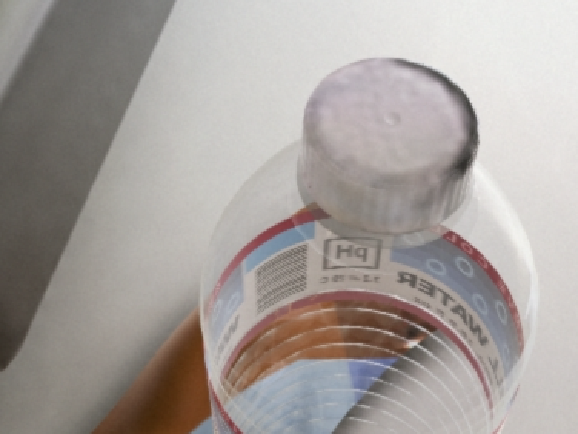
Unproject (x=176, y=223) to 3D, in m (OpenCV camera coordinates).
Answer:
(-0.041, 0.003, 0.385)

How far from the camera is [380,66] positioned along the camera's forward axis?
0.164 meters

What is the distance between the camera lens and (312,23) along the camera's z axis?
448 mm

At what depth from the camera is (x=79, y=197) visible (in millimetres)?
293

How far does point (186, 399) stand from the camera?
12.29 inches

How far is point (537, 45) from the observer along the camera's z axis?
442 mm

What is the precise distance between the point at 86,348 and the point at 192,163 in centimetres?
8.5

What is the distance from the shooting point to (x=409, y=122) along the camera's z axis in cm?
15.7

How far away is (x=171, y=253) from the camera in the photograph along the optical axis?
14.87 inches

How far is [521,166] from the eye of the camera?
15.87 inches

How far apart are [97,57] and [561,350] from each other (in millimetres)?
184

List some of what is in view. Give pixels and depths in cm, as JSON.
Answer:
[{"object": "water bottle", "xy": [323, 423], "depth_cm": 17.5}]

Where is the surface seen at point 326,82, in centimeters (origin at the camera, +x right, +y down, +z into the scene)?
(0.6, -2.1, 16.1)
